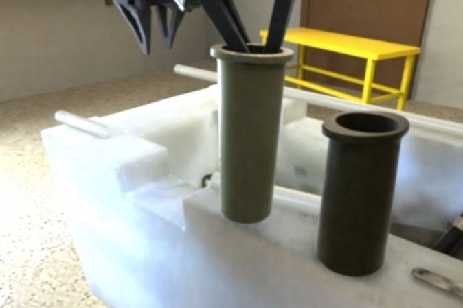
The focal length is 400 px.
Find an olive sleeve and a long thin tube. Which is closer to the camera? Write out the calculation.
Olive sleeve: at (239, 83), depth ≈ 24.5 cm
Long thin tube: at (316, 98), depth ≈ 60.9 cm
Compare the depths: 24.5 < 60.9
Closer: olive sleeve
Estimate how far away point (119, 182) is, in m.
0.422
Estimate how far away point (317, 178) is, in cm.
63.1
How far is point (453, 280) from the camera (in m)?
0.269
